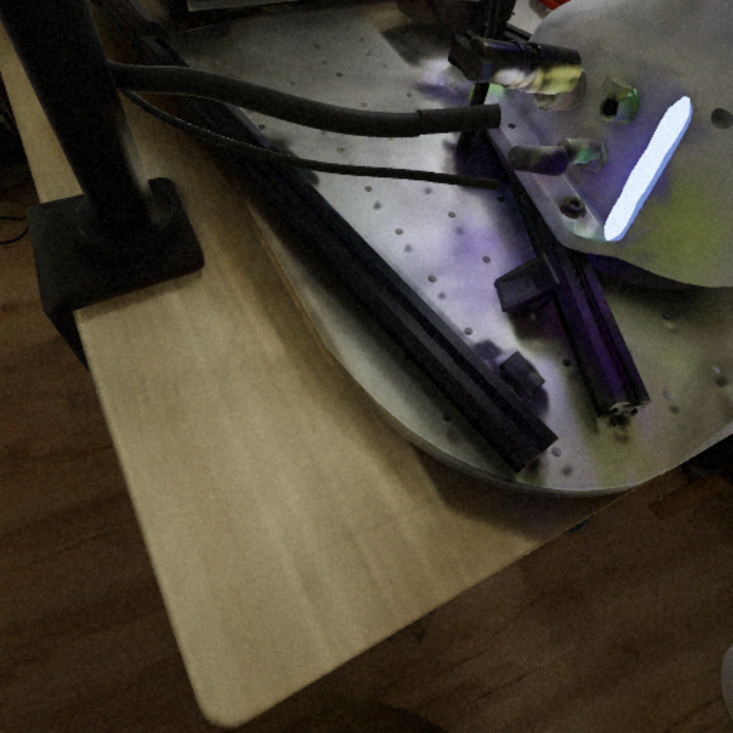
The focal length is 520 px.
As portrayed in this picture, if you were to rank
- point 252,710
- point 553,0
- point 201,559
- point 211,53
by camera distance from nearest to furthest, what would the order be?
point 252,710 → point 201,559 → point 211,53 → point 553,0

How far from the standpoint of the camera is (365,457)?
10.34 inches

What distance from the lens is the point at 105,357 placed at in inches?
10.74

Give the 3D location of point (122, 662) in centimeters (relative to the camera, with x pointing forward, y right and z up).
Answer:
(87.2, -41.2, -49.9)

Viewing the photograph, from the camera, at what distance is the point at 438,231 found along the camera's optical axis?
1.070 ft

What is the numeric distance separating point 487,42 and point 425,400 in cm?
17.7

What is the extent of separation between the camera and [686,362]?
0.298 meters

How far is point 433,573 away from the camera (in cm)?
23.8

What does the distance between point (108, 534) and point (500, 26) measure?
3.339 ft

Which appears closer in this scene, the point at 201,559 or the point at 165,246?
the point at 201,559

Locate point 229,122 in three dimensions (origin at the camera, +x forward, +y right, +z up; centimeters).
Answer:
(32.4, -8.6, 15.3)

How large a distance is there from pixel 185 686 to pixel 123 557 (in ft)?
0.819

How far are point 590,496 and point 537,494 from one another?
2.8 centimetres

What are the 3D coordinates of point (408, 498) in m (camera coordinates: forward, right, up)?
(0.255, 0.021, -0.065)

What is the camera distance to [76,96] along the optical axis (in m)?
0.229

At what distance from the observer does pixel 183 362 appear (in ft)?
0.908

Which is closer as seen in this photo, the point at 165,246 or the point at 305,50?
the point at 165,246

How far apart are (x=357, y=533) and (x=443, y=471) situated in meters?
0.054

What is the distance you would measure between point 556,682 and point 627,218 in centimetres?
94.6

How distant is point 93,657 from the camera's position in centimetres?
87.0

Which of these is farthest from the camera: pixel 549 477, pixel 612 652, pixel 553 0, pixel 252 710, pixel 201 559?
pixel 612 652

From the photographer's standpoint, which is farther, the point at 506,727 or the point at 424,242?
the point at 506,727

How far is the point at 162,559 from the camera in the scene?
0.747 feet
